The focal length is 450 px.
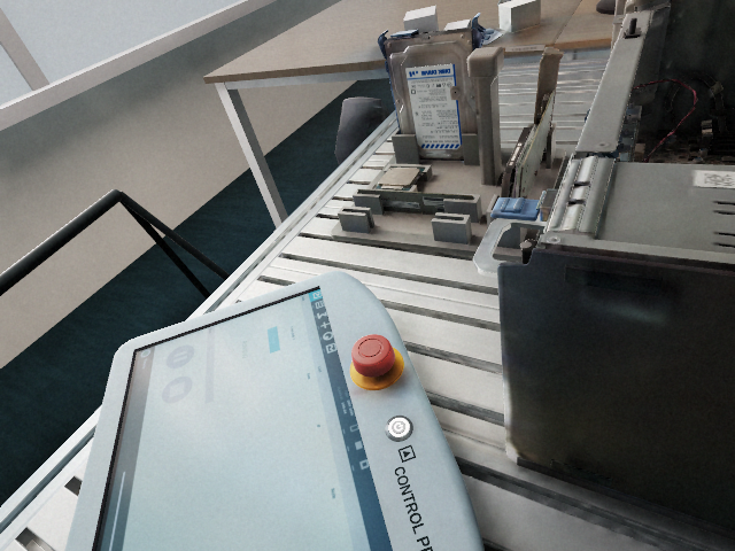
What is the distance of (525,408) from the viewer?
0.780ft

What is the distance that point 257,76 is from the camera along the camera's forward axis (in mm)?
1530

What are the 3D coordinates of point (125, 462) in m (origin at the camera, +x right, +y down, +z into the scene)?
(-0.161, 0.125, 0.302)

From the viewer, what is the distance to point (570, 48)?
41.95 inches

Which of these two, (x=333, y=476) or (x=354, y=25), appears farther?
(x=354, y=25)

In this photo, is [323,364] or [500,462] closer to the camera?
[500,462]

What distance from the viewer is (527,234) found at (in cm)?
43.5

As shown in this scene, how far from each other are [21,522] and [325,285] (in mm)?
281

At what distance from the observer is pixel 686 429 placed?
193 millimetres

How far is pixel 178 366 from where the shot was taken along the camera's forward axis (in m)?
0.359

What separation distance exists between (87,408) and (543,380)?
69.61 inches

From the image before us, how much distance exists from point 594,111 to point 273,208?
1.844 m

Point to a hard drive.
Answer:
(424, 99)

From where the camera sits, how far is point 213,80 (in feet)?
5.361

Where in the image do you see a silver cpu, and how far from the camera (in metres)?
[407, 177], 0.542 metres

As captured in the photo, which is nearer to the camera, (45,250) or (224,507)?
(224,507)

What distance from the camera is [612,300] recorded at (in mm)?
168

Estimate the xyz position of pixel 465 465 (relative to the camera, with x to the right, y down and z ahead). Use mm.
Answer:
(65, 126, 299)

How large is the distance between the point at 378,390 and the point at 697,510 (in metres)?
0.178
